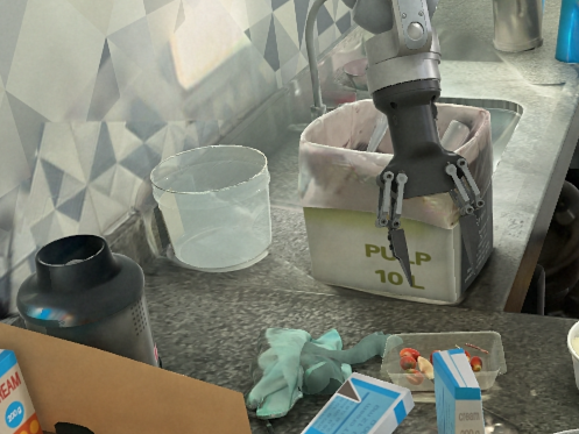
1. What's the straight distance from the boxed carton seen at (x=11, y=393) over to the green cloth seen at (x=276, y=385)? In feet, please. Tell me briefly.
Best guess: 1.0 feet.
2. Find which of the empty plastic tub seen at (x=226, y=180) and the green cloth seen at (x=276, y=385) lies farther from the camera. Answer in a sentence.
My answer is the empty plastic tub.
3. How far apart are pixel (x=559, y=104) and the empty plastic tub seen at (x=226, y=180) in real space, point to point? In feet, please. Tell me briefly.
approx 2.6 feet
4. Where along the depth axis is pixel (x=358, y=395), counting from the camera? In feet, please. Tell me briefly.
3.3 feet.
